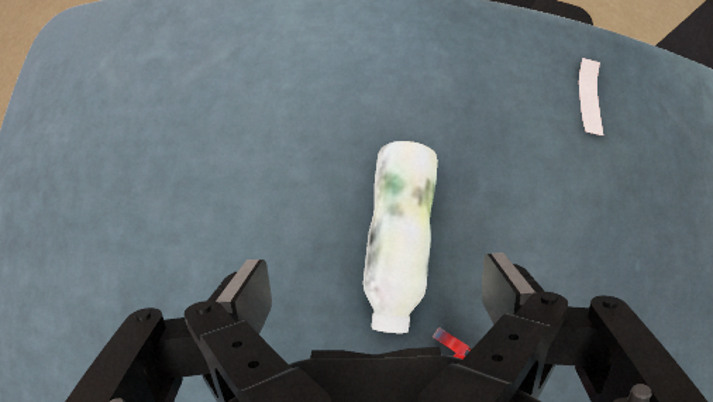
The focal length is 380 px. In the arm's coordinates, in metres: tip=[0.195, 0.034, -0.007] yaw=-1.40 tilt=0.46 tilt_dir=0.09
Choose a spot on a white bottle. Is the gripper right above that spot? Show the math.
White bottle: at (392, 212)
Spot straight below the gripper: (372, 276)
Gap right in the image ≈ 0.012 m
Gap up in the image ≈ 0.036 m
Image right, in the arm's axes = (cos(yaw), sin(yaw)) = (cos(-1.40), sin(-1.40)) = (0.170, -0.985)
Image up, in the arm's axes = (-sin(yaw), cos(yaw)) = (0.985, 0.170)
Move = gap right · image right + gap up · image up = 0.012 · (0.170, -0.985) + 0.036 · (0.985, 0.170) = (0.037, -0.006) m
New position = tip + move = (0.195, 0.034) + (0.037, -0.006) = (0.232, 0.028) m
Length of the move = √(0.037² + (-0.006)²) = 0.037 m
Lined up (within 0.02 m)? 0.037 ≥ 0.02, so no
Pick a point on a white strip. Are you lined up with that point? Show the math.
White strip: at (593, 123)
Spot straight below the gripper: (372, 276)
Gap right in the image ≈ 0.184 m
Gap up in the image ≈ 0.112 m
Image right, in the arm's axes = (cos(yaw), sin(yaw)) = (cos(-1.40), sin(-1.40)) = (0.170, -0.985)
Image up, in the arm's axes = (-sin(yaw), cos(yaw)) = (0.985, 0.170)
Move = gap right · image right + gap up · image up = 0.184 · (0.170, -0.985) + 0.112 · (0.985, 0.170) = (0.142, -0.162) m
New position = tip + move = (0.195, 0.034) + (0.142, -0.162) = (0.337, -0.128) m
Length of the move = √(0.142² + (-0.162)²) = 0.215 m
Lined up (within 0.02 m)? 0.215 ≥ 0.02, so no
